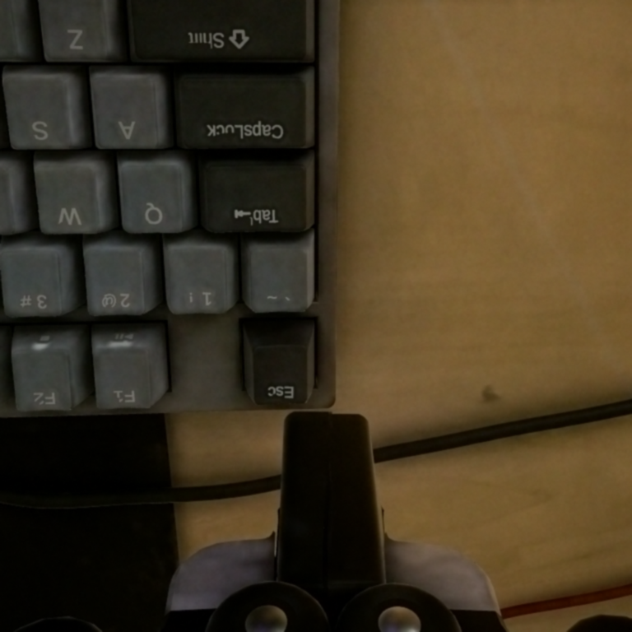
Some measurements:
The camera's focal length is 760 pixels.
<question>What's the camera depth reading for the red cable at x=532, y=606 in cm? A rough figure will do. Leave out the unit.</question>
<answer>27</answer>
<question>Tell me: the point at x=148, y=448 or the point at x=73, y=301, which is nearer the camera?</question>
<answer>point at x=73, y=301</answer>
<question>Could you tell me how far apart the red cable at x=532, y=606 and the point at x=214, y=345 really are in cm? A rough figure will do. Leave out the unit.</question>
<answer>16</answer>
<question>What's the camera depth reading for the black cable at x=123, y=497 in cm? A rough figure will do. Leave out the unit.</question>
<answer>23</answer>
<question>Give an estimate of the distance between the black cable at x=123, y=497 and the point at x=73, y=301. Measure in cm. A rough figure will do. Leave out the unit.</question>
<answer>8</answer>
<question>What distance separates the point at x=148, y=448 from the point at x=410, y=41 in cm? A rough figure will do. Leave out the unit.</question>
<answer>14</answer>
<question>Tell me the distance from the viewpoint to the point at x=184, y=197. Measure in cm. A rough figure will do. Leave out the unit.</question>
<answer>18</answer>
